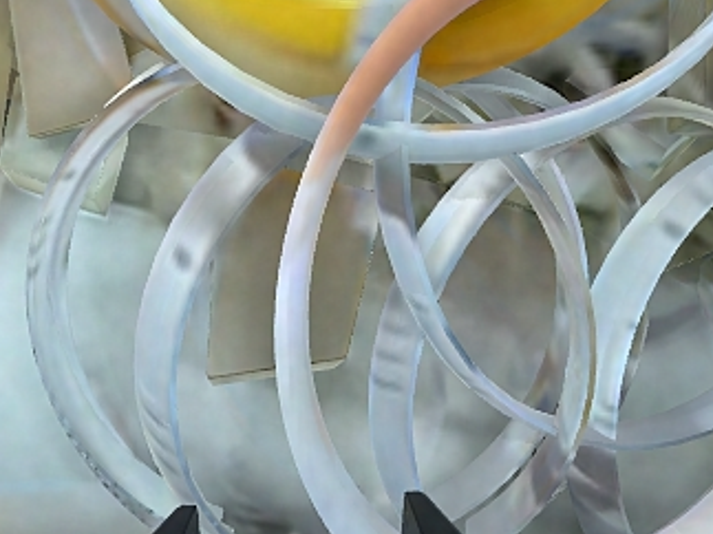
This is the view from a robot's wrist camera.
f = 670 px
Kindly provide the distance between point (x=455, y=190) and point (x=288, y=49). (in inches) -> 2.4
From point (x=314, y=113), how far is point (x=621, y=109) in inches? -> 2.8
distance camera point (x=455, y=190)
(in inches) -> 7.5
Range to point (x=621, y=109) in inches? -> 6.4
